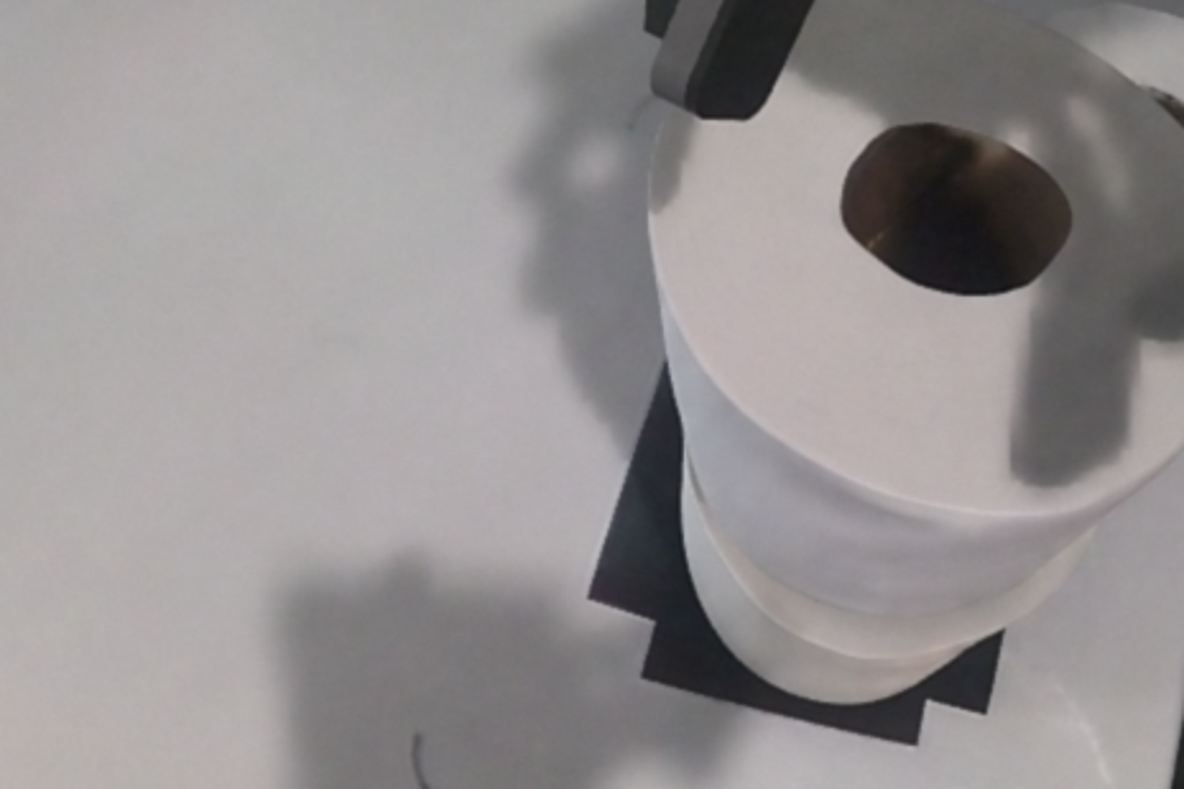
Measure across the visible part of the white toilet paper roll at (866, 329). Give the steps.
Physical size ~ 13.3 cm
Edges: (691, 458), (1165, 111)
Apparent size = sqrt((1165 - 691)**2 + (458 - 111)**2) = 587 px
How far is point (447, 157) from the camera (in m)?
0.45
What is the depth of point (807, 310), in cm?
18.2
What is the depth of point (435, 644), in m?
0.36
